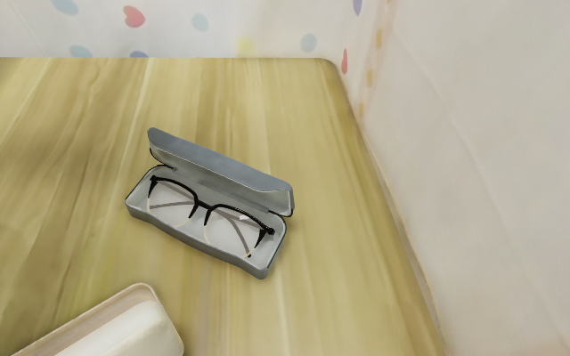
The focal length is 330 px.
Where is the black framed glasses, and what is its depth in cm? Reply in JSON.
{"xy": [166, 192], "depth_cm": 33.7}
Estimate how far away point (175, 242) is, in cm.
32.9
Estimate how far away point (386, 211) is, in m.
0.375
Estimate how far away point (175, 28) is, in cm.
57.5
